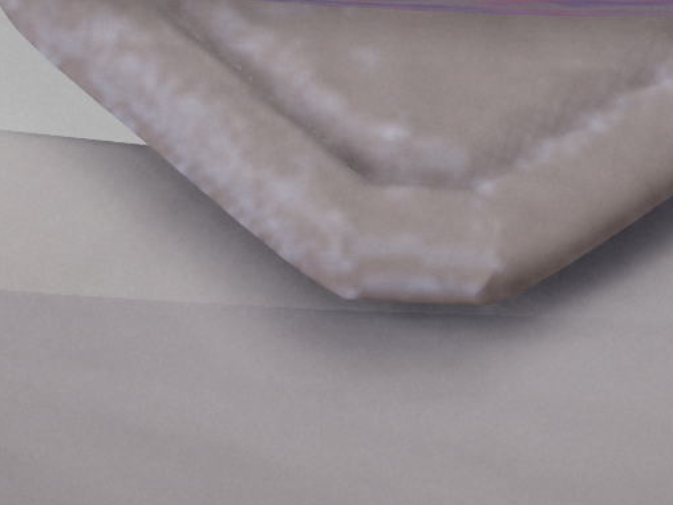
- At what distance from the camera does the spot at pixel (x=325, y=182) appear? Tell me briefly.
- Roughly 333mm from the viewpoint.
- So how far away from us is the spot at pixel (x=268, y=93) in this picture? Tell me briefly.
- Looks like 353mm.
- What's the camera depth reading for the spot at pixel (x=343, y=184)? Tell me briefly.
- Roughly 333mm.
- Distance of the spot at pixel (x=270, y=97) from the lens? Tell me briefly.
- Roughly 352mm.
- From where this photo was taken, how far away is the spot at pixel (x=373, y=23)? Tell me briefly.
- Roughly 362mm.
- What is the distance between the camera and the spot at pixel (x=621, y=87)? Tell me briefly.
- Close to 359mm.
